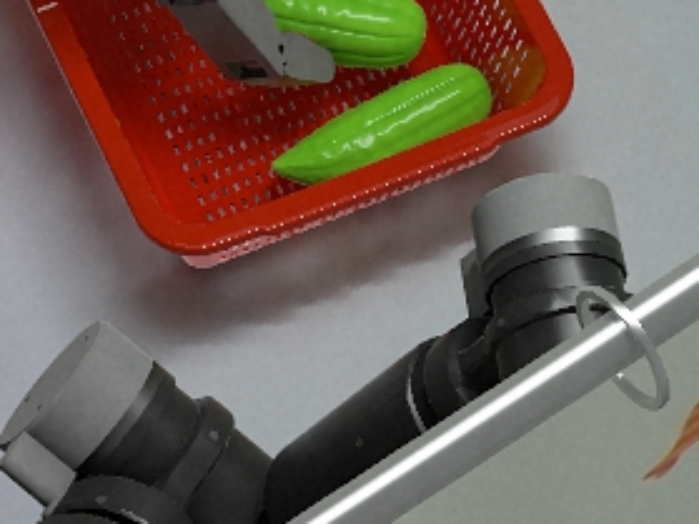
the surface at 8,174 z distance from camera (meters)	2.4
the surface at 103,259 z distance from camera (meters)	2.4
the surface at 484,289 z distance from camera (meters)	1.7
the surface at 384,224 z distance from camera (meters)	2.4
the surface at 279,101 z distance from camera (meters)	2.4
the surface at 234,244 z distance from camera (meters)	2.2
